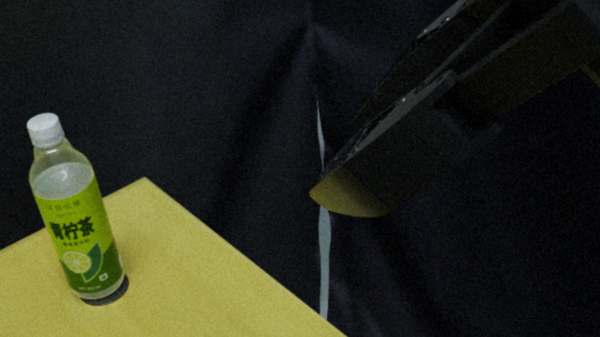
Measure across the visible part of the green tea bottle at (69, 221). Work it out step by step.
Physical size ≈ 6.3 cm
Edge pixels: (47, 229), (105, 209)
Apparent size = √((105 - 47)² + (229 - 209)²) = 61 px
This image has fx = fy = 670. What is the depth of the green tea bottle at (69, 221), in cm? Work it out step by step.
Distance = focal length · physical size / apparent size = 670 · 6.3 / 61 = 69.2 cm
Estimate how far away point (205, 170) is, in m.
1.134
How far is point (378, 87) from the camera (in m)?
0.321
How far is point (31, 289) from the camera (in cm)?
78.0
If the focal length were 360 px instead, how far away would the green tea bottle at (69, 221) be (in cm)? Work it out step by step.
Distance = focal length · physical size / apparent size = 360 · 6.3 / 61 = 37.2 cm
